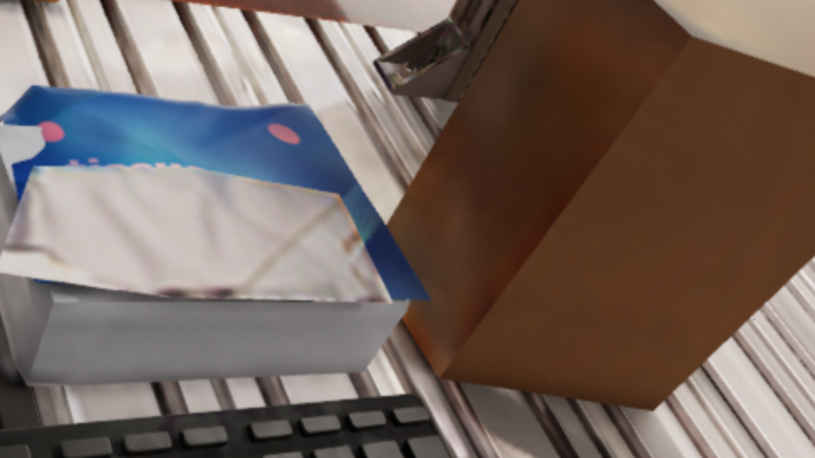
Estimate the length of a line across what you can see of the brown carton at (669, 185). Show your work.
Physical size ≈ 14.9 cm
Edges: (476, 71), (804, 265)
Size in pixels = √((804 - 476)² + (265 - 71)²) = 381 px
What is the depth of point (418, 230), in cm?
40.4
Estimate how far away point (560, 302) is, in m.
0.380
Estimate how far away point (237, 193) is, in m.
0.341
